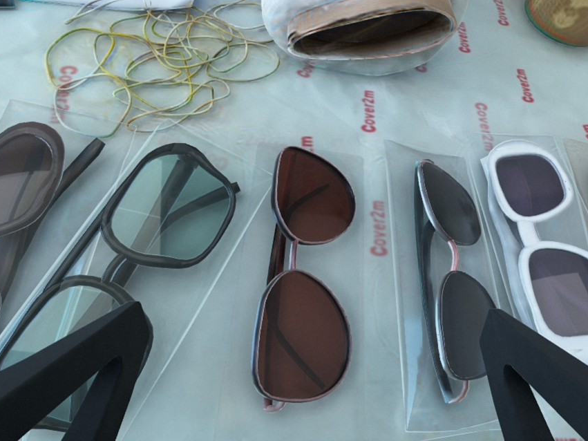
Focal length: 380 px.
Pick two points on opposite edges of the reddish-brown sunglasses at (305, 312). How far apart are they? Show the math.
Real size ≈ 13.5 cm
Edges: (295, 402), (324, 158)
Apparent size = sqrt((324 - 295)^2 + (402 - 158)^2) = 246 px
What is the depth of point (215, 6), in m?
0.295
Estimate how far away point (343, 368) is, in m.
0.193
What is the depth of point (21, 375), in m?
0.069
